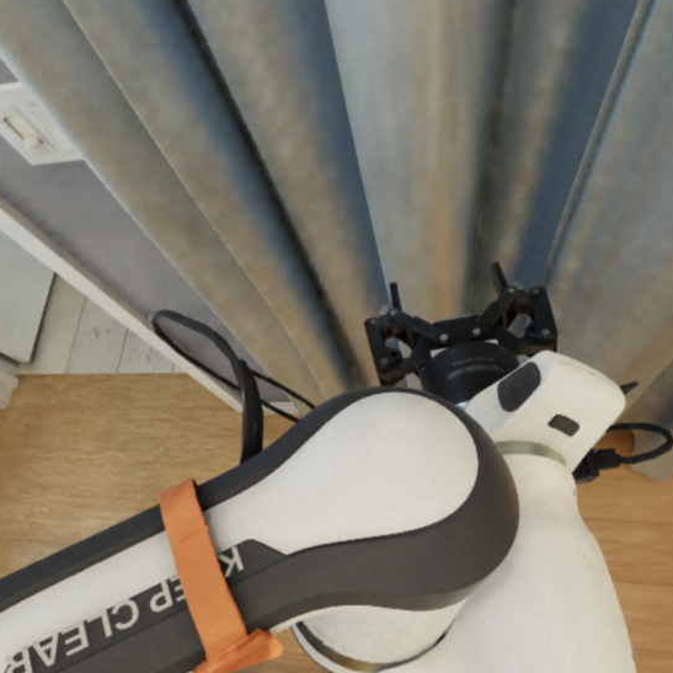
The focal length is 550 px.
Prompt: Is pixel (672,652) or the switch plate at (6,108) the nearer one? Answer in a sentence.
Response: In the comparison between pixel (672,652) and the switch plate at (6,108), the closer to the camera is the switch plate at (6,108).

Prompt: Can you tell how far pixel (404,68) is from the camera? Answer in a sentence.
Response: The camera is separated from pixel (404,68) by 34.4 cm.

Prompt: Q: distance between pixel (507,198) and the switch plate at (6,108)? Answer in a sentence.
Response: The direct distance between pixel (507,198) and the switch plate at (6,108) works out to 53.4 cm.

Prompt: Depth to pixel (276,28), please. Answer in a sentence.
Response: From the viewpoint of this photo, pixel (276,28) is 37.8 cm away.

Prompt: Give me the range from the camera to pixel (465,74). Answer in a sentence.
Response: The camera sees pixel (465,74) at a depth of 36.0 cm.

